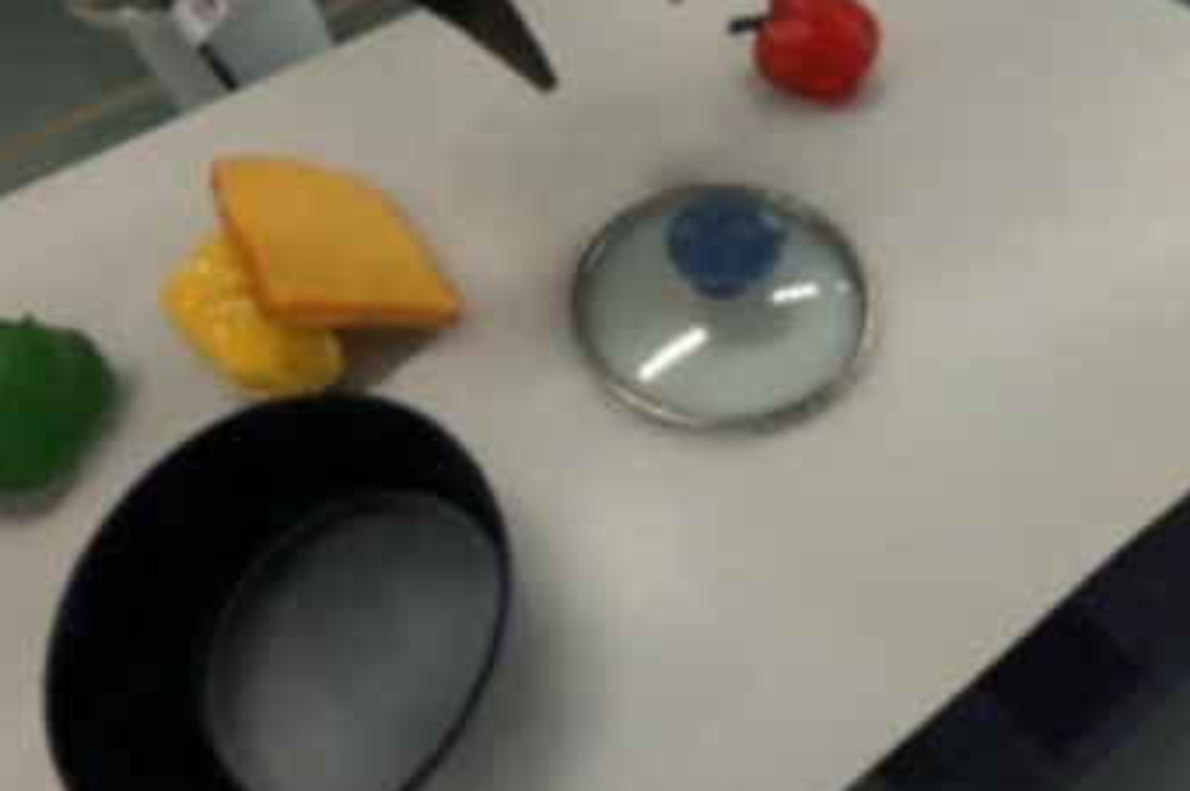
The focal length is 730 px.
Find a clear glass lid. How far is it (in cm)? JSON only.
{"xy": [701, 278], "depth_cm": 37.1}
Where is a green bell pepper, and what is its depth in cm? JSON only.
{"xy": [1, 379], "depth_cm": 36.3}
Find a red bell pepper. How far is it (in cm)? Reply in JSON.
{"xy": [799, 40], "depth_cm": 46.4}
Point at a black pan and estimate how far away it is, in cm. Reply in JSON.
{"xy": [309, 638], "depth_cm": 34.3}
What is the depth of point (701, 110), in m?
0.507
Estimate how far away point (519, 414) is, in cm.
39.8
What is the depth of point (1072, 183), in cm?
45.0
